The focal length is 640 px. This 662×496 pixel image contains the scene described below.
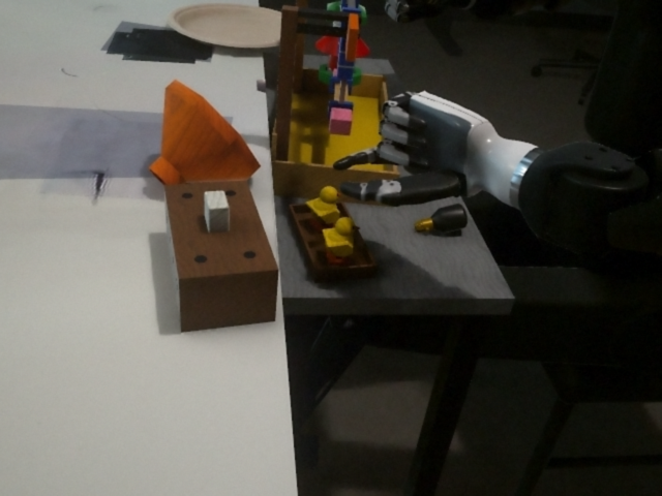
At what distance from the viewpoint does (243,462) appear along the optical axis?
1.283 ft

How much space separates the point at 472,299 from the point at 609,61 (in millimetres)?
457

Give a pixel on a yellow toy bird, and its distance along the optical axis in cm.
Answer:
(325, 207), 68.6 cm

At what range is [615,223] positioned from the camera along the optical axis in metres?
0.469

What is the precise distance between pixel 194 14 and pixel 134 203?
59.0cm

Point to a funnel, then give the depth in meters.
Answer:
[192, 150], 0.597 meters

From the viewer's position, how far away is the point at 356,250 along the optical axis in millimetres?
681

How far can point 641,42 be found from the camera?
0.813m

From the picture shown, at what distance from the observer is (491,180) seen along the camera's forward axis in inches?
21.30

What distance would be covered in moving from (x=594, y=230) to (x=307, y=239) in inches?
12.01

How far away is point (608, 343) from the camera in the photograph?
0.930 meters

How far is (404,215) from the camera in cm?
75.9

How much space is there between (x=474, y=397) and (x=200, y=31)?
967 millimetres

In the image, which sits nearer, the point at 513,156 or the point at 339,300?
the point at 513,156

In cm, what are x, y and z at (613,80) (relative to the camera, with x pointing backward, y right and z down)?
(-87.0, 38.3, -22.8)

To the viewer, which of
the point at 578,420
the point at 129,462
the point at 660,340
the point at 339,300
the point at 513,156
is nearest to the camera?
the point at 129,462

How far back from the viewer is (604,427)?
4.660 ft

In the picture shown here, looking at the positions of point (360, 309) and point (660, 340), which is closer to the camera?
point (360, 309)

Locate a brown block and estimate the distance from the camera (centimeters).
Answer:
(216, 243), 48.6 centimeters

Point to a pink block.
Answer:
(345, 119)

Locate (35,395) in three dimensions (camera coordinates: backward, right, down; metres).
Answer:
(-0.417, -0.192, 0.096)

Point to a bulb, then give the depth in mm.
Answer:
(452,216), 717 mm
